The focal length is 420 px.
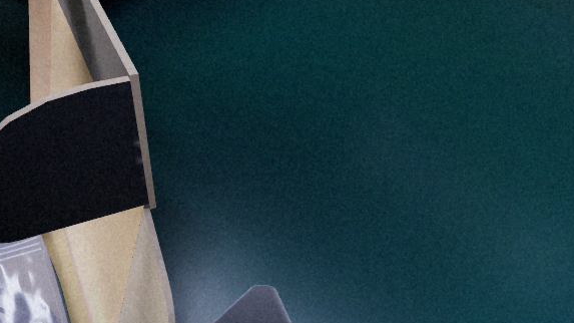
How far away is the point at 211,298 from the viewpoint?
7.81 inches

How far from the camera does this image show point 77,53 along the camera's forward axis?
0.122m

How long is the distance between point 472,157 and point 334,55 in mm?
122

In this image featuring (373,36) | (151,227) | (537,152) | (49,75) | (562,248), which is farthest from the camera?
(373,36)

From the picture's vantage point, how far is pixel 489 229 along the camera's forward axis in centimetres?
21.9

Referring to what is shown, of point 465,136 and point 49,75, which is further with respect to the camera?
point 465,136

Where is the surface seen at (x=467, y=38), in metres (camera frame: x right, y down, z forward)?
(0.139, -0.094, 0.318)

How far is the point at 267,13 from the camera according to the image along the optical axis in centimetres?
33.9

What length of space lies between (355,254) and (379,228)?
20 mm

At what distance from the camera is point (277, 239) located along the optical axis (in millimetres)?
217

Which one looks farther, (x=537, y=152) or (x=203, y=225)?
(x=537, y=152)

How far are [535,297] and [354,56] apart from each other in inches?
7.53

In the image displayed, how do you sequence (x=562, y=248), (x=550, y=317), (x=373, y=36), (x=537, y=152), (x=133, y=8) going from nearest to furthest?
1. (x=550, y=317)
2. (x=562, y=248)
3. (x=537, y=152)
4. (x=373, y=36)
5. (x=133, y=8)

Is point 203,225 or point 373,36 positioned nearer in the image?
point 203,225

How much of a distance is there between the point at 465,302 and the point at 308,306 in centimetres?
7.4

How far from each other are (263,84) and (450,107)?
0.126 meters

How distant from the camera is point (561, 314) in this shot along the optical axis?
192 millimetres

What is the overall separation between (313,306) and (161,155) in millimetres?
125

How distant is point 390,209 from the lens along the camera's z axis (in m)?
0.227

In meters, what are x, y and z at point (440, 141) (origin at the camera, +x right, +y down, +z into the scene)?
(0.094, -0.012, 0.255)

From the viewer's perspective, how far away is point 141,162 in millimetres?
77

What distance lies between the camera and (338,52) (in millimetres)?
309

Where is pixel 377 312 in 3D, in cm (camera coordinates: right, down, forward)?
(4.2, 7.0, 19.3)
